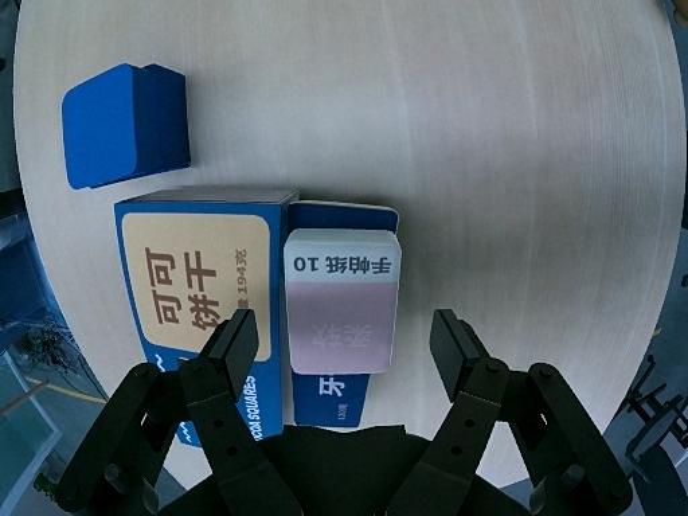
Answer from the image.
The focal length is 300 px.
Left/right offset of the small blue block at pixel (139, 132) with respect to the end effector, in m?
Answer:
Approximately 0.101m left.
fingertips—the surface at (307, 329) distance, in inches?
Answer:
I'd put it at 0.8in.
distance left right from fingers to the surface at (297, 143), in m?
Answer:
Just about 0.028m left.
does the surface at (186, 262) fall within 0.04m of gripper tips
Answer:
no
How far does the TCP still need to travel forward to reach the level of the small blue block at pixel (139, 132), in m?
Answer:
Still 0.015m.
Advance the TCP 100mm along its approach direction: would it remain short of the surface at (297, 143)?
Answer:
no
